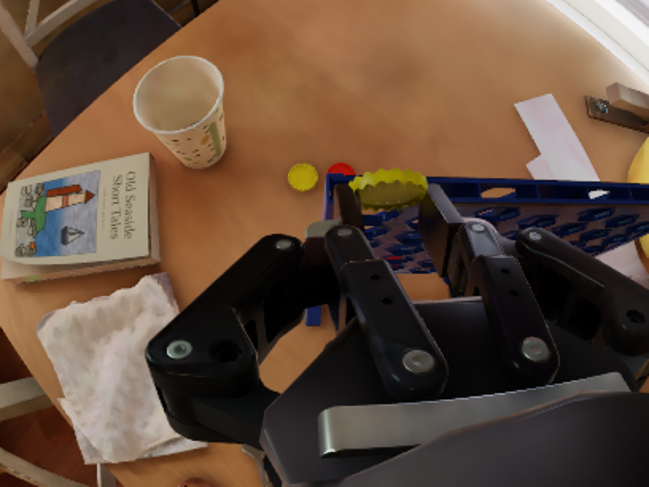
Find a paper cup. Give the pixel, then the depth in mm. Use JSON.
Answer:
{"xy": [163, 104], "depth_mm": 408}

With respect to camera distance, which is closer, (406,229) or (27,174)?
(406,229)

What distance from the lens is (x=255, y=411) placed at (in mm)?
80

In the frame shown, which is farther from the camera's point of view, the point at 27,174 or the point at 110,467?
the point at 27,174

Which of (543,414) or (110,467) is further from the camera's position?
(110,467)

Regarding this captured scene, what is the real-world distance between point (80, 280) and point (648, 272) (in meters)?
0.694

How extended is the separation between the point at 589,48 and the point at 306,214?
0.525 metres

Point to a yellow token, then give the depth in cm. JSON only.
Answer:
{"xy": [406, 187], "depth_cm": 16.0}

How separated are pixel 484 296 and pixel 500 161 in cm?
43.1

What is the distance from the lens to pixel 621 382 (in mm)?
72

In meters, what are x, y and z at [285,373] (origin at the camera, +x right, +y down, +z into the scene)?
(-0.038, 0.129, 0.410)

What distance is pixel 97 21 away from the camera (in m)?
0.809

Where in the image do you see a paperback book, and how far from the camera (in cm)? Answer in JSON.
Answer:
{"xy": [37, 237], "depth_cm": 39.3}

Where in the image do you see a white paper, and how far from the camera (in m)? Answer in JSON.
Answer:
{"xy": [568, 156], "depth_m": 0.482}

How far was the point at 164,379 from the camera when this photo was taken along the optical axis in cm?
8.0

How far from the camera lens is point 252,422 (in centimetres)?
7.8

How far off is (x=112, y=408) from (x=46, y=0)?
111.5 cm

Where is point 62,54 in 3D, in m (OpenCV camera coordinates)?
(-0.601, -0.420, 0.781)

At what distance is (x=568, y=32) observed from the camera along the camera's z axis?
21.37 inches

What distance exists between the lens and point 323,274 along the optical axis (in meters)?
0.124

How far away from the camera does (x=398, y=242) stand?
27.6 cm
